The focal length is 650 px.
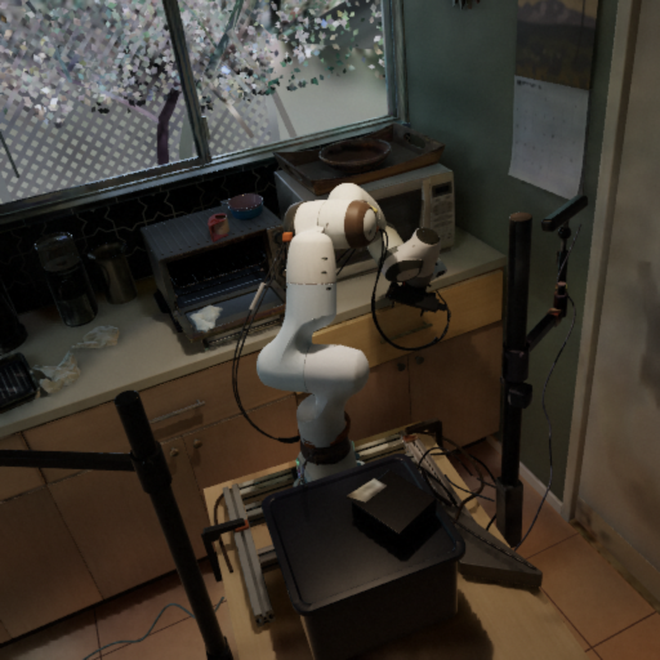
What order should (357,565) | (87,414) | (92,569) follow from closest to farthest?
(357,565) < (87,414) < (92,569)

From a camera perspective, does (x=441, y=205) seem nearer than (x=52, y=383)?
No

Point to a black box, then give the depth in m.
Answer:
(389, 513), 1.251 m

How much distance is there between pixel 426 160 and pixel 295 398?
91.7 centimetres

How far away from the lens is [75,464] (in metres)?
1.06

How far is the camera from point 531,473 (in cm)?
257.7

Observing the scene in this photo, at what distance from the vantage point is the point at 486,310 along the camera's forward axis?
7.638 feet

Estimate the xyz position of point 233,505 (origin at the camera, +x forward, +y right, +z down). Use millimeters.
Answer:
(1613, -238, 436)

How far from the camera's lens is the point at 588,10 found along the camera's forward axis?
1591 mm

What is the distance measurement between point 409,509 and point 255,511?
47.0cm

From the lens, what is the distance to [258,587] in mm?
1404

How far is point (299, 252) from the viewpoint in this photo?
53.73 inches

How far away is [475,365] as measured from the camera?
2455 mm

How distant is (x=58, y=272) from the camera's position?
2.14 metres

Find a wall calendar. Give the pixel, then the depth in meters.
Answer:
[551, 124], 1.832 meters

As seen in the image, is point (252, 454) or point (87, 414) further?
point (252, 454)

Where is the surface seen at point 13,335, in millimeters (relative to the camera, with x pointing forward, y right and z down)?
(2122, -1032, 19)

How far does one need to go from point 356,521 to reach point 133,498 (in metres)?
1.04

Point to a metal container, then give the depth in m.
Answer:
(110, 271), 2.222 m

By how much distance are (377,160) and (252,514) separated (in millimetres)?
1232
